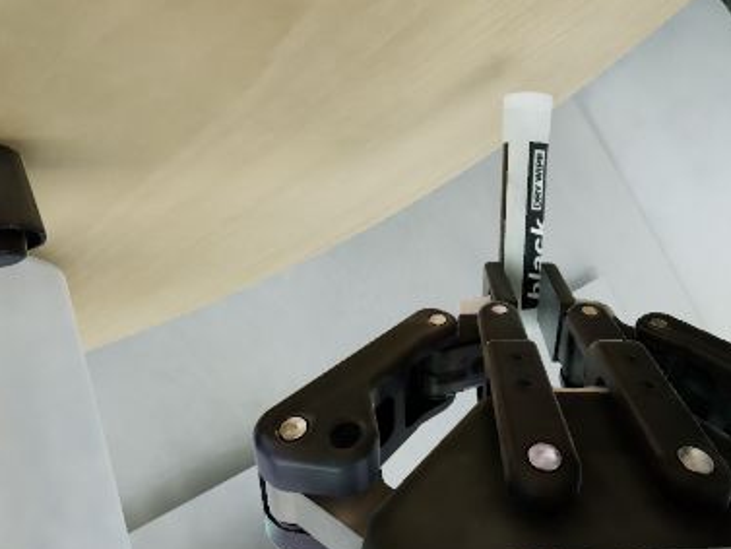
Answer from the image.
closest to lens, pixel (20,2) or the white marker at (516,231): pixel (20,2)
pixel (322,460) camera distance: 8.1 cm
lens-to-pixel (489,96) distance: 17.0 cm
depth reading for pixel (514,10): 12.2 cm
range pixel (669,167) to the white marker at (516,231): 155.7 cm
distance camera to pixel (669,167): 126.5 cm
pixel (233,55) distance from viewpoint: 11.3 cm
